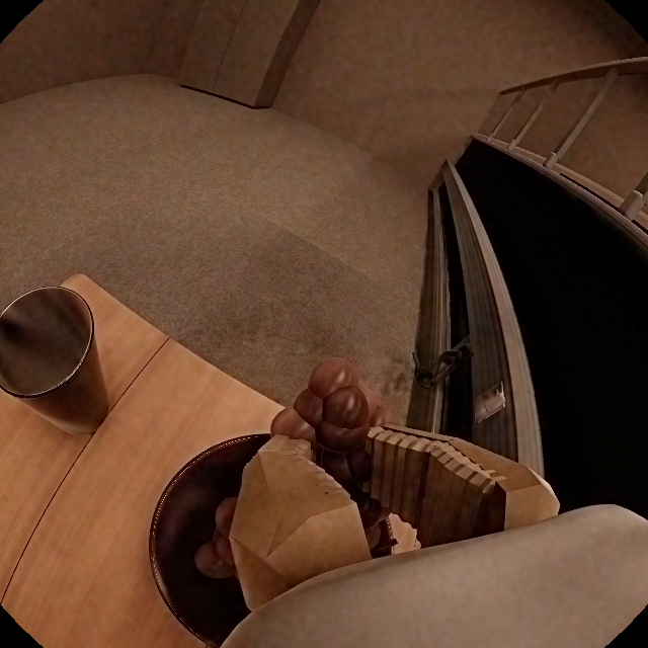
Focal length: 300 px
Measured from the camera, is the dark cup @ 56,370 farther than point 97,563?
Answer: Yep.
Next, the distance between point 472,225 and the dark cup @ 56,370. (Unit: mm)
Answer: 1370 millimeters.
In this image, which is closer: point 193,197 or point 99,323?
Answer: Point 99,323.
